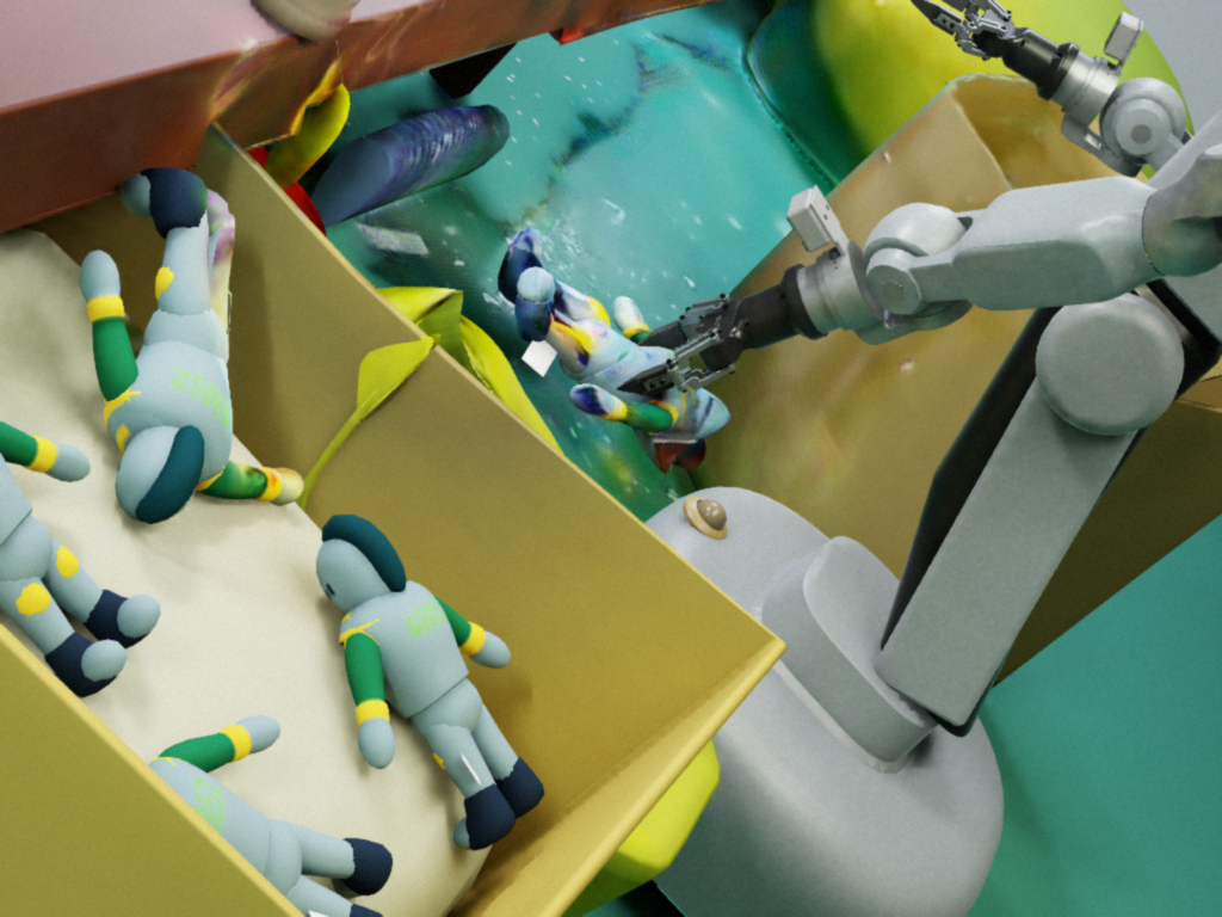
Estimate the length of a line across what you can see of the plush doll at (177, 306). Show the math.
True size: about 24.8 cm
Edge pixels: (153, 167), (211, 496)
Size in pixels = sqrt((211 - 153)^2 + (496 - 167)^2) = 334 px
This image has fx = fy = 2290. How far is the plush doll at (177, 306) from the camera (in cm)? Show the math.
Distance = focal length * true size / size in pixels = 2290 * 24.8 / 334 = 170.0 cm
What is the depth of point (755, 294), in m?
2.049
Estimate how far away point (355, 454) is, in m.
1.800
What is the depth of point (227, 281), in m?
1.707
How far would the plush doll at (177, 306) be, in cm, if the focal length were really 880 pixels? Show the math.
Distance = focal length * true size / size in pixels = 880 * 24.8 / 334 = 65.3 cm
